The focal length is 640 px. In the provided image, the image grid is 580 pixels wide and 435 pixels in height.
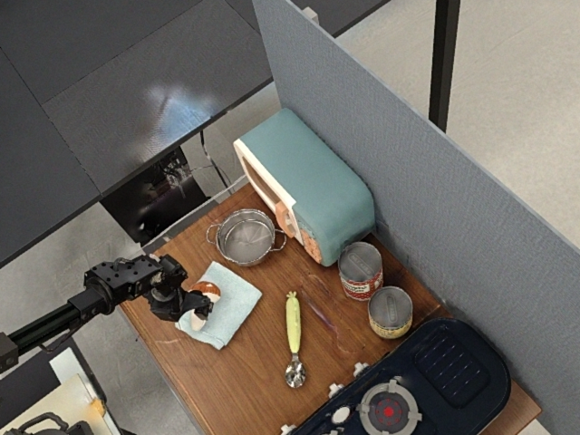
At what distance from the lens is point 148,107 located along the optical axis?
1207 mm

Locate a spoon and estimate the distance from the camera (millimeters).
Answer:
(298,373), 982 millimeters

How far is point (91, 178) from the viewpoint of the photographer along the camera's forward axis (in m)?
1.153

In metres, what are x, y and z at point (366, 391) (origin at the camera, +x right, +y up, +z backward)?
(0.110, -0.250, -0.921)

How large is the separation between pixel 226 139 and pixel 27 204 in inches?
37.87

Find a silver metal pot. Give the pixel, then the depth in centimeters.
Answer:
(245, 241), 110.3 centimeters

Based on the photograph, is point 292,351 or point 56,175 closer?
point 292,351

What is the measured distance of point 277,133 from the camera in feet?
3.314

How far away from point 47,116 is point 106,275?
57.9 centimetres

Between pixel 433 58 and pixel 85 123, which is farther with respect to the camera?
pixel 433 58

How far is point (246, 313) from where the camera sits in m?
1.035

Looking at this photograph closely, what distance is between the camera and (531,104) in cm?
193.0

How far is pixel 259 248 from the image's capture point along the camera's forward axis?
1.093 meters

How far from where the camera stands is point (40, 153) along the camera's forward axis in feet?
3.926

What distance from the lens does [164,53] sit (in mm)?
1262

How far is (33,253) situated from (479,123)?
141.0cm

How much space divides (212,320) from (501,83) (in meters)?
1.351

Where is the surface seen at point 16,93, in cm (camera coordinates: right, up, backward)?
(-54.2, 24.6, -127.4)

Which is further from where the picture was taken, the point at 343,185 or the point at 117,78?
the point at 117,78
